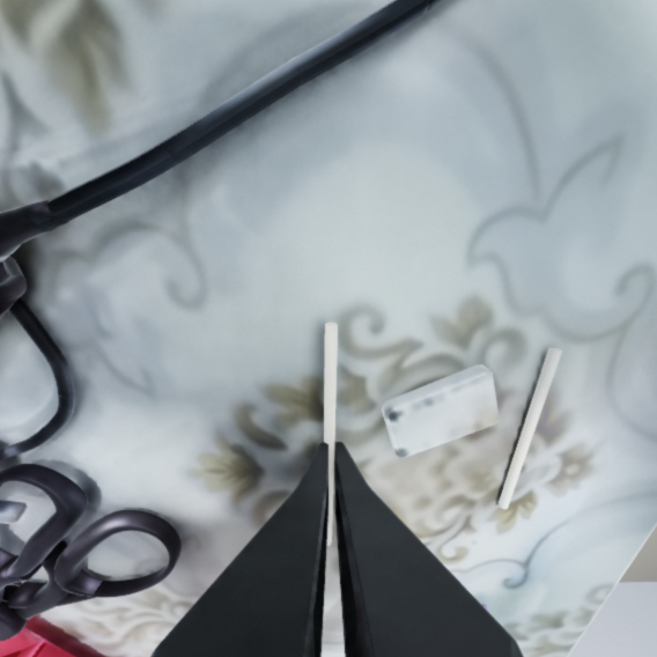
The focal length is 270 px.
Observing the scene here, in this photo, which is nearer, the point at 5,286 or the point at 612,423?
the point at 5,286

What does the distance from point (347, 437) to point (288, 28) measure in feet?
0.41

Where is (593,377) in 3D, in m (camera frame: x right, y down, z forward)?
(0.106, 0.022, 0.100)

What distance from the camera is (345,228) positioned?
0.09 m

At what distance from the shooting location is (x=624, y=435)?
105 millimetres

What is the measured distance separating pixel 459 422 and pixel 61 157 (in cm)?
15.0

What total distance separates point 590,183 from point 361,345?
84 millimetres

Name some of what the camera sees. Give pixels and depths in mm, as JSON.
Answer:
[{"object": "black scissors", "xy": [12, 611], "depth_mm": 113}, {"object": "small white block", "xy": [464, 415], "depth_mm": 94}, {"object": "thin off-white stick", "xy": [532, 412], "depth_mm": 99}, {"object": "thin beige stick", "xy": [330, 353], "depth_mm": 88}]

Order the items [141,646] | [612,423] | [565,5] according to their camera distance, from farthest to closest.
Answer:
1. [141,646]
2. [612,423]
3. [565,5]

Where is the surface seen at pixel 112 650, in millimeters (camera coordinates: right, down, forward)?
(-138, 210, 136)

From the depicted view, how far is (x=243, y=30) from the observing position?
83 millimetres

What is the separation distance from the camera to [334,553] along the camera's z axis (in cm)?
11.9

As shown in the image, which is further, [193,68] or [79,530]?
[79,530]

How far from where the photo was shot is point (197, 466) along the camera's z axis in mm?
108

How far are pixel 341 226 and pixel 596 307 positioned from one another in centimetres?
9.4

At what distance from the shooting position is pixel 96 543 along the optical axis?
104 millimetres

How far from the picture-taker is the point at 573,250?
9.1cm

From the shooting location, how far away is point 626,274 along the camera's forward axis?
0.303 ft
